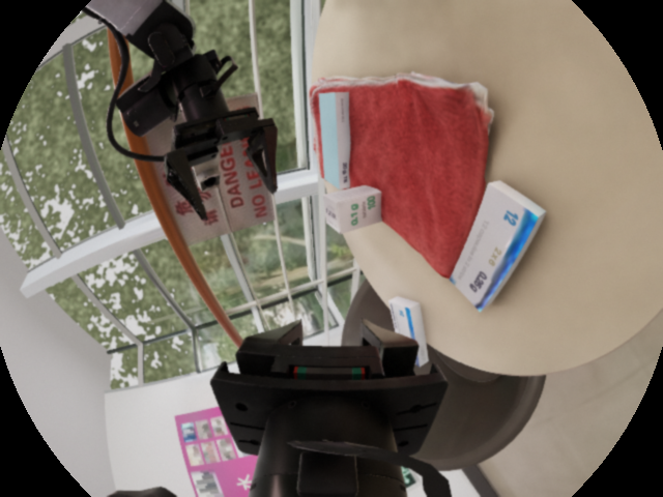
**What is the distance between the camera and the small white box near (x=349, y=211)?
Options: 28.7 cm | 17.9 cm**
28.7 cm

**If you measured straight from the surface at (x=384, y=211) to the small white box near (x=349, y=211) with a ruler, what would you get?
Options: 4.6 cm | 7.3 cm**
4.6 cm

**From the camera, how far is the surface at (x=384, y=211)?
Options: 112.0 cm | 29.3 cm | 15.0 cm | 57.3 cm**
29.3 cm

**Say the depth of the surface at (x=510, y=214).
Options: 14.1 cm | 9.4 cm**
14.1 cm

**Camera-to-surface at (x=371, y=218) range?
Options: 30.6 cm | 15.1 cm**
30.6 cm

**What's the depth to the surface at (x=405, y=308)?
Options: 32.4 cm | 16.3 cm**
32.4 cm

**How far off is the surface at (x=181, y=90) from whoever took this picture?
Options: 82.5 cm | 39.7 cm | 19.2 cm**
19.2 cm

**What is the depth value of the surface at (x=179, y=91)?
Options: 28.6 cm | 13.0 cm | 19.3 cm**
19.3 cm

